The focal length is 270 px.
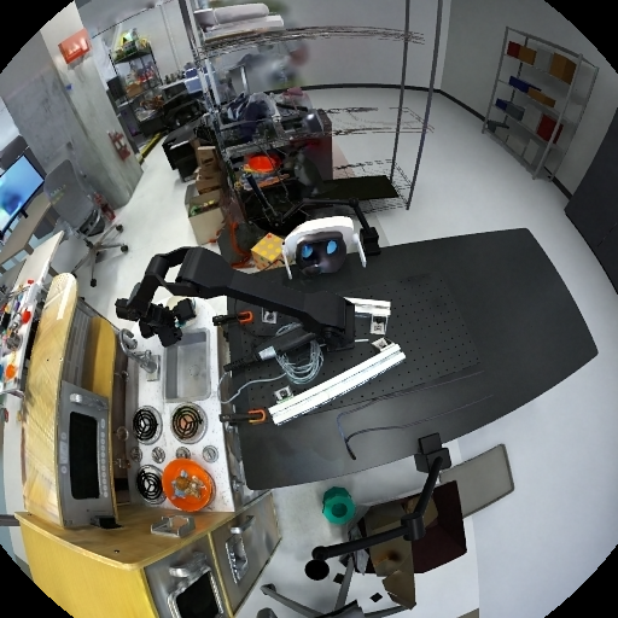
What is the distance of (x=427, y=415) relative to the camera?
560 millimetres

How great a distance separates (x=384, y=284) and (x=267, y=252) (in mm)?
966

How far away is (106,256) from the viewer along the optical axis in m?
1.966

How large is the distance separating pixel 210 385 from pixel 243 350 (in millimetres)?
221

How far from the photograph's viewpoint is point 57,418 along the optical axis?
33.0 centimetres

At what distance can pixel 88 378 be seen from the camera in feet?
1.793

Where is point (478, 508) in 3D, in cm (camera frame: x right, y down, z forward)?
(85.7, 101.0, 89.0)

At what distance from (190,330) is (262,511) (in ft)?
2.478

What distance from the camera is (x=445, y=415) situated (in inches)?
21.79

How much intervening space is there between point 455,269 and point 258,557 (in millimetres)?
1155

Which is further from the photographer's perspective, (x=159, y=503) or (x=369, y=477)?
(x=369, y=477)

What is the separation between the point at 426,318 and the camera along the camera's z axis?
2.206ft

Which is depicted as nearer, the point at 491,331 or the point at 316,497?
the point at 491,331

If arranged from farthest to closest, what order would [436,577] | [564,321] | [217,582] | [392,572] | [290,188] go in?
[290,188] → [436,577] → [564,321] → [392,572] → [217,582]

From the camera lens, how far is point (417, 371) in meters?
0.605

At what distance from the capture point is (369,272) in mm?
770

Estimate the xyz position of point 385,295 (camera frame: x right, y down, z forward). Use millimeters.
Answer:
(211, -38, 715)
